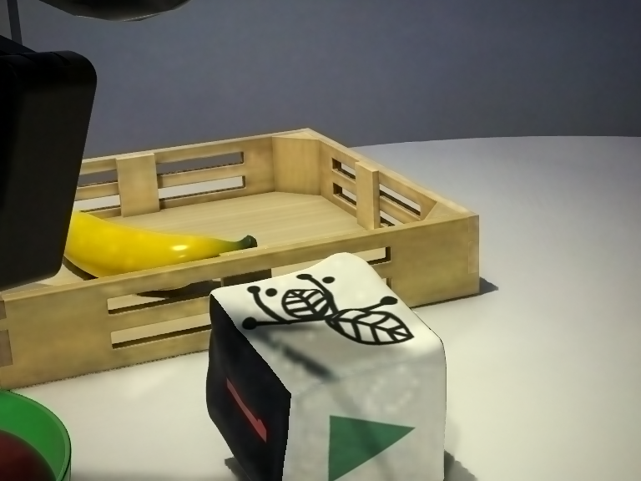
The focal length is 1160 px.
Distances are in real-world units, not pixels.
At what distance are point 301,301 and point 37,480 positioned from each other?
15.2 cm

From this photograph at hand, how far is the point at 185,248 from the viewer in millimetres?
732

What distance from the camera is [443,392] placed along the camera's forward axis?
1.625 feet

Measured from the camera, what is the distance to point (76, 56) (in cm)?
27.4

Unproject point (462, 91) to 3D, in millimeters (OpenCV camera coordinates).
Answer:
(197, -206, 1600)

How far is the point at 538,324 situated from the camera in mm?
690

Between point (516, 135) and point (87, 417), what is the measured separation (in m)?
1.126

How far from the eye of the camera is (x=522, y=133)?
5.336 feet

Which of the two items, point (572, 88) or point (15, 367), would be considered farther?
point (572, 88)

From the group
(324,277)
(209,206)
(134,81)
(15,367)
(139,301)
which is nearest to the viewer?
(324,277)

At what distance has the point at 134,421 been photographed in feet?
1.946

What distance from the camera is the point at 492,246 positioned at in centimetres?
82.6

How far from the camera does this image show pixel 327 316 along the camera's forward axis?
1.620ft

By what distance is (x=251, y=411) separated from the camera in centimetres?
48.6

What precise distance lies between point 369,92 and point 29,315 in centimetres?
101.8

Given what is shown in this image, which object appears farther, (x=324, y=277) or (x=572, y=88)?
(x=572, y=88)

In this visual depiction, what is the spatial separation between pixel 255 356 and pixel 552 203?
0.498 meters

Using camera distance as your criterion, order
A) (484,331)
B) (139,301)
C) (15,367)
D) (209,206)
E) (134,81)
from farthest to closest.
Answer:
(134,81) → (209,206) → (139,301) → (484,331) → (15,367)

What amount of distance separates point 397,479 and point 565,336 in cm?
20.6

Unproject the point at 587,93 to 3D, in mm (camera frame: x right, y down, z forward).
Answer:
(373, -205, 1618)

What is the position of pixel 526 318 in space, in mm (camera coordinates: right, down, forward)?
(124, 47, 699)

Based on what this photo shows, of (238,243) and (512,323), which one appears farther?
(238,243)

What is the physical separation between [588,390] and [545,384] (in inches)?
0.88
